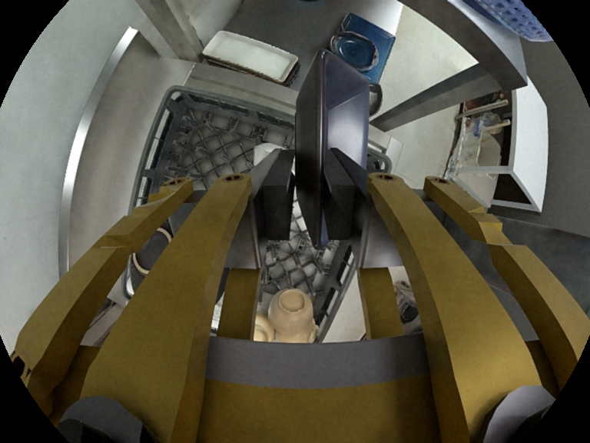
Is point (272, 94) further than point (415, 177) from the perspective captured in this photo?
No

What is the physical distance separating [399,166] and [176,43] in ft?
4.665

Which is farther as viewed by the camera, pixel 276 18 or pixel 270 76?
pixel 276 18

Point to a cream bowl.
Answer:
(282, 314)

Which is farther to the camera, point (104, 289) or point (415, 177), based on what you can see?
point (415, 177)

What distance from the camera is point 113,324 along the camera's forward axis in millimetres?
395

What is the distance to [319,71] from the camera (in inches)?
2.78

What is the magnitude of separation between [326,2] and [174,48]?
60.5 centimetres

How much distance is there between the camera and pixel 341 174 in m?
0.076

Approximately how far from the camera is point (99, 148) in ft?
1.092

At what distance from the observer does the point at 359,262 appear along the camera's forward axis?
0.204 feet

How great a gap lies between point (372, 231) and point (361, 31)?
0.852 m

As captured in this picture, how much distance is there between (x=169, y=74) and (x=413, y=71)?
170.1cm

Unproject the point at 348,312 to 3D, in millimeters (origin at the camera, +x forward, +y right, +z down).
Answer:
(1478, 394, 671)

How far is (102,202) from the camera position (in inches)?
16.03

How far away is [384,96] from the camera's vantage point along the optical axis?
4.118 feet

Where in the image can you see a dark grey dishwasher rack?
[156,173]

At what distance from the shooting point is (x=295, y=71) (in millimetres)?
489

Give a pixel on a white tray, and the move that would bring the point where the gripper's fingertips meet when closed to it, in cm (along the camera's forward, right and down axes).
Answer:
[256, 51], offset (33.8, -11.1, -43.2)

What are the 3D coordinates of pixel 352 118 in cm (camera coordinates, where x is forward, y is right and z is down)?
(12.4, 3.6, -6.5)
